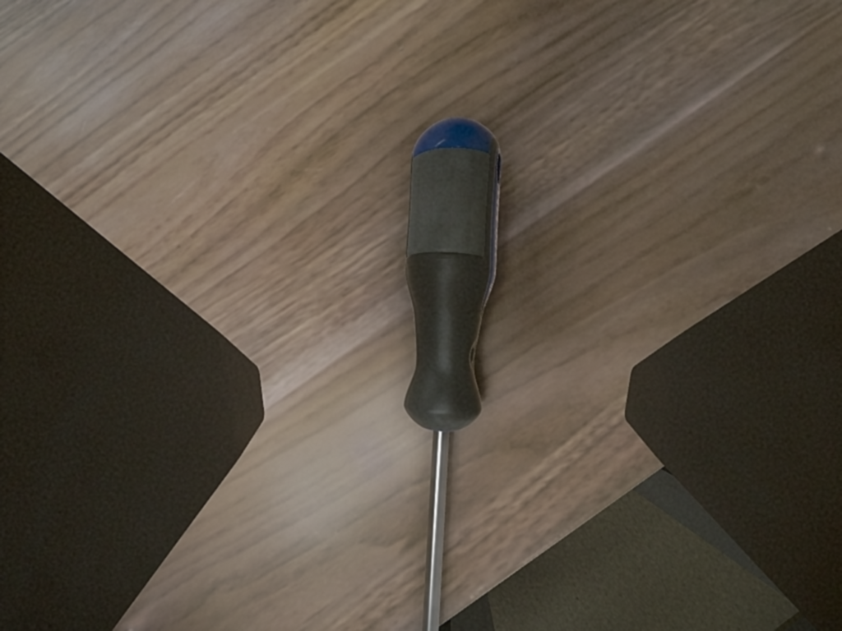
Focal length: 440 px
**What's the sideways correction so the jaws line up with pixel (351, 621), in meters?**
My estimate is 0.032 metres to the left.

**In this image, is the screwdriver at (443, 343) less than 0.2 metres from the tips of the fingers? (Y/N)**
Y

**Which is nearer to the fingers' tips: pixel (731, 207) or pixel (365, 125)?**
Pixel (365, 125) is nearest.

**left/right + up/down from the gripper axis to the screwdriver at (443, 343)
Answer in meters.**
Go 0.003 metres to the right and 0.014 metres down.

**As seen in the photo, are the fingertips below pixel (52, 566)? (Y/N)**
N.

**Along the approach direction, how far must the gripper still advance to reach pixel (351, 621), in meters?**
0.047 metres.

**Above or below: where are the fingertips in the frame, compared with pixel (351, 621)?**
In the frame, the fingertips are above pixel (351, 621).

